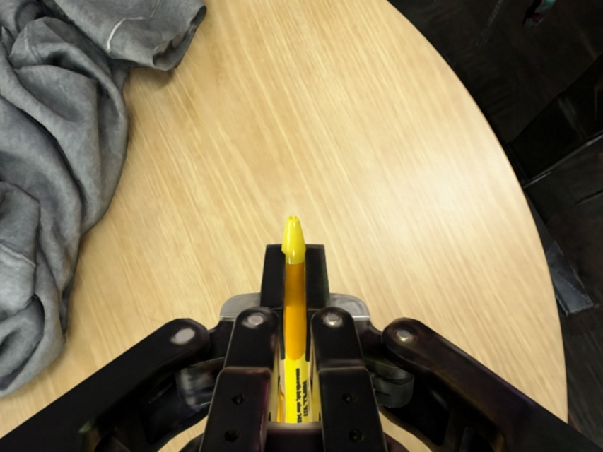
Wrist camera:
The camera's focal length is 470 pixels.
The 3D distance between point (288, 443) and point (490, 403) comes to 45 mm.
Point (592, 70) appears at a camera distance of 538 mm.
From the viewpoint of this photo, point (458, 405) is 109 mm away.
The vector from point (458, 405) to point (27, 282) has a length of 354 mm.
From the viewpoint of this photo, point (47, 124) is 359 mm away.
